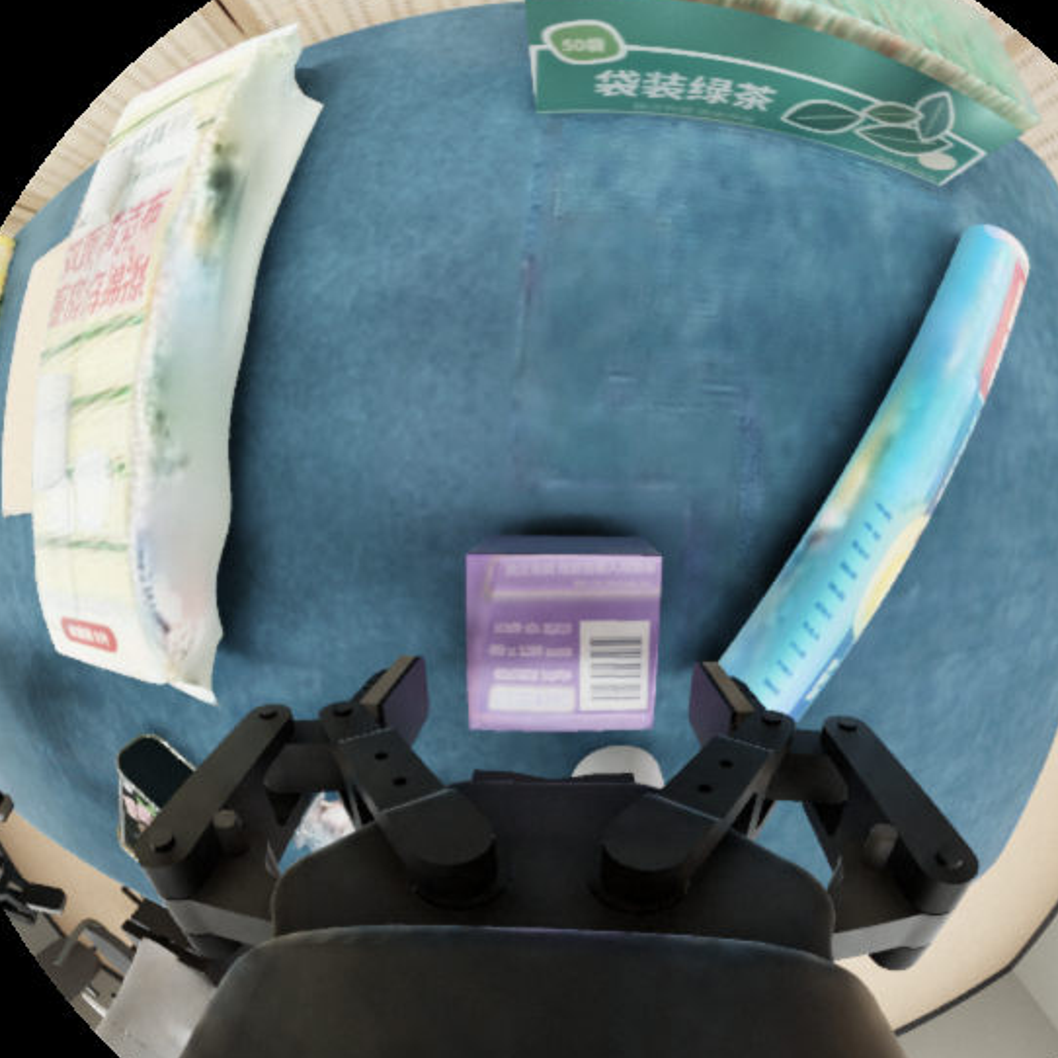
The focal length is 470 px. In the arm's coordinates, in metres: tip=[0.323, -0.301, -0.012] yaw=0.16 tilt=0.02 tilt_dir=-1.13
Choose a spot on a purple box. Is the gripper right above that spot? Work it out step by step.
Purple box: at (555, 611)
Where the gripper would land: (559, 665)
Offset right in the picture ≈ -0.001 m
Offset up in the picture ≈ 0.019 m
Picture right, in the arm's axes = (cos(yaw), sin(yaw)) = (cos(0.16), sin(0.16)) = (0.987, 0.159)
Picture up, in the arm's axes = (-sin(yaw), cos(yaw)) = (-0.159, 0.987)
Move = offset right * picture right + offset up * picture up = -0.001 * (0.987, 0.159) + 0.019 * (-0.159, 0.987) = (-0.004, 0.019) m
Goal = tip + move = (0.323, -0.301) + (-0.004, 0.019) = (0.319, -0.282) m
Distance to move = sqrt((-0.004)^2 + 0.019^2) = 0.019 m
Lined up (within 0.02 m)? 0.019 < 0.02, so yes
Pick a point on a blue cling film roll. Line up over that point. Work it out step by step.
Blue cling film roll: at (971, 326)
Where the gripper would land: (559, 665)
Offset right in the picture ≈ 0.180 m
Offset up in the picture ≈ 0.151 m
Picture right, in the arm's axes = (cos(yaw), sin(yaw)) = (cos(0.16), sin(0.16)) = (0.987, 0.159)
Picture up, in the arm's axes = (-sin(yaw), cos(yaw)) = (-0.159, 0.987)
Move = offset right * picture right + offset up * picture up = 0.180 * (0.987, 0.159) + 0.151 * (-0.159, 0.987) = (0.154, 0.178) m
Goal = tip + move = (0.323, -0.301) + (0.154, 0.178) = (0.477, -0.123) m
Distance to move = sqrt(0.154^2 + 0.178^2) = 0.235 m
Lined up before moving (within 0.02 m)? 0.235 >= 0.02, so no
